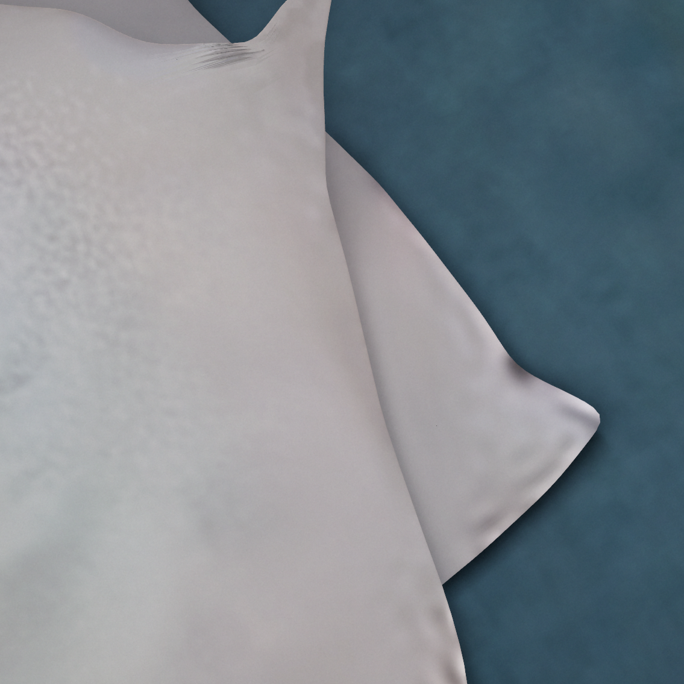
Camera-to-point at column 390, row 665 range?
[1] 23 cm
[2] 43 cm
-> [2]
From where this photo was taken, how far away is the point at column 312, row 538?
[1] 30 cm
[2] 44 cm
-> [2]
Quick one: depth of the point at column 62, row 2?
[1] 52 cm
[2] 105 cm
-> [1]
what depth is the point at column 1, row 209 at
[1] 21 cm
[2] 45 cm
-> [2]
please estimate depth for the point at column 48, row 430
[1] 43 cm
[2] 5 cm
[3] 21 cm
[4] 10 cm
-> [1]
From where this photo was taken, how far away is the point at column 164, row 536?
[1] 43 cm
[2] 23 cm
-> [1]
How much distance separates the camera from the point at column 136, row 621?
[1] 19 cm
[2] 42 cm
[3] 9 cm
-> [2]
